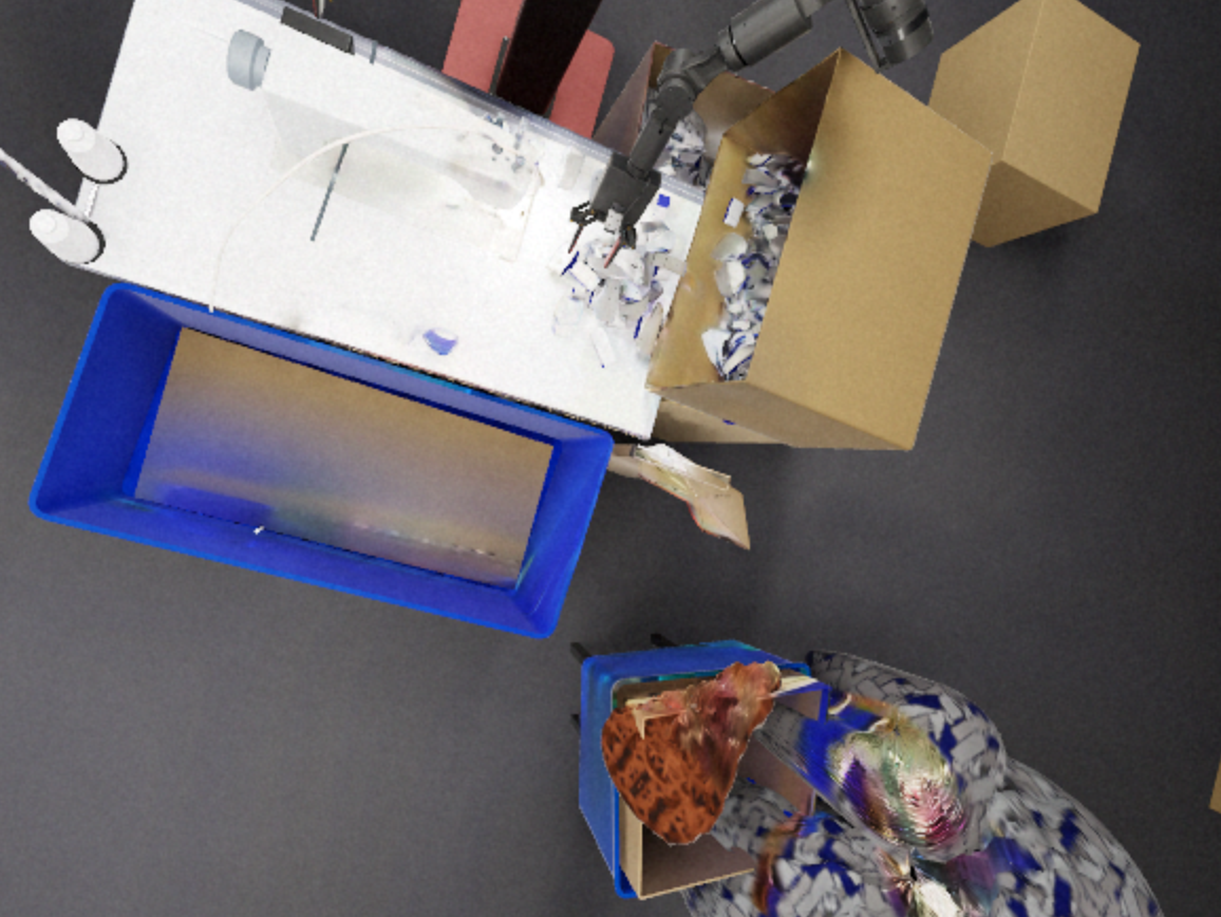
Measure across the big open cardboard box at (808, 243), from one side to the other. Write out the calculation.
Physical span ≈ 56.6 cm
Edge pixels: (701, 209), (956, 292)
Span in pixels = sqrt((956 - 701)^2 + (292 - 209)^2) = 268 px
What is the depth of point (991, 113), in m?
2.31
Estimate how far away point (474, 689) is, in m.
2.22
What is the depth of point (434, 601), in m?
1.51
